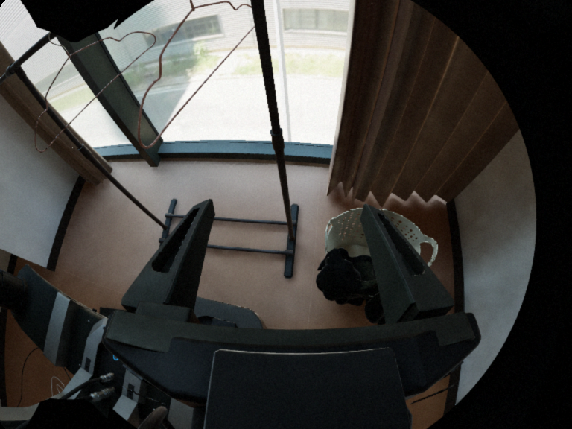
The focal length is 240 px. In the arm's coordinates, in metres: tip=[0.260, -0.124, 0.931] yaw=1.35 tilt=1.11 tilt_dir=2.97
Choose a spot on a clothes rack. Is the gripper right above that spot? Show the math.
Clothes rack: at (259, 20)
Where the gripper would land: (299, 305)
Offset right in the picture ~ -0.046 m
Offset up in the picture ~ 0.316 m
Picture right, in the arm's axes = (cos(yaw), sin(yaw)) = (cos(1.35), sin(1.35)) = (0.219, 0.976)
Picture up, in the arm's axes = (-sin(yaw), cos(yaw)) = (-0.976, 0.219)
Move = offset right * picture right + offset up * picture up = -0.046 * (0.219, 0.976) + 0.316 * (-0.976, 0.219) = (-0.318, 0.024) m
Target = tip + move = (0.260, -0.124) + (-0.318, 0.024) = (-0.058, -0.100) m
Length of the move = sqrt((-0.318)**2 + 0.024**2) = 0.319 m
Lined up (within 0.02 m)? 0.319 >= 0.02, so no
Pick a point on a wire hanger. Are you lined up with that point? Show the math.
Wire hanger: at (160, 59)
Where the gripper would land: (299, 305)
Offset right in the picture ~ -0.177 m
Offset up in the picture ~ 0.238 m
Picture right, in the arm's axes = (cos(yaw), sin(yaw)) = (cos(1.35), sin(1.35)) = (0.219, 0.976)
Picture up, in the arm's axes = (-sin(yaw), cos(yaw)) = (-0.976, 0.219)
Move = offset right * picture right + offset up * picture up = -0.177 * (0.219, 0.976) + 0.238 * (-0.976, 0.219) = (-0.271, -0.121) m
Target = tip + move = (0.260, -0.124) + (-0.271, -0.121) = (-0.011, -0.245) m
Length of the move = sqrt((-0.271)**2 + (-0.121)**2) = 0.297 m
Lined up (within 0.02 m)? 0.297 >= 0.02, so no
